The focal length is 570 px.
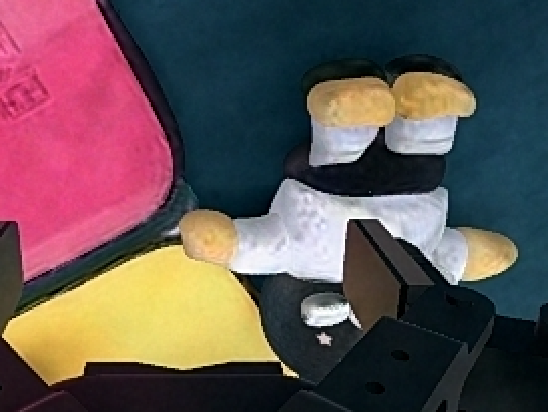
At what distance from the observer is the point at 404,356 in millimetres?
88

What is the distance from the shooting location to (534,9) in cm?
30.7

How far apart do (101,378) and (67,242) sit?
0.755ft

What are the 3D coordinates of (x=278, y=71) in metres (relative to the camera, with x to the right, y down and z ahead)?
(0.000, -0.067, 0.285)

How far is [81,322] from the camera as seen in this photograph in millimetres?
328

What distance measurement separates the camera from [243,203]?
1.052 ft

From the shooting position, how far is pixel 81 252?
30.3cm

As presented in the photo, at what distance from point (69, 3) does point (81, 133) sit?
2.49 inches

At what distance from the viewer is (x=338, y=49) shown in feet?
0.945

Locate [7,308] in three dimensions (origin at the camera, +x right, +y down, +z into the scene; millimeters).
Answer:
(-65, 25, 131)

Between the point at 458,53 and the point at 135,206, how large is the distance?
18.5 cm

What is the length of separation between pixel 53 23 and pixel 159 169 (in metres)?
0.090

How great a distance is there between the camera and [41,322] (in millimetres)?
320

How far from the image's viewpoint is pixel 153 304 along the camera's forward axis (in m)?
0.335

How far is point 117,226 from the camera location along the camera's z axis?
30.1cm

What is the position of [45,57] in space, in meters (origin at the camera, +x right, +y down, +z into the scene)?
(-0.105, -0.068, 0.244)
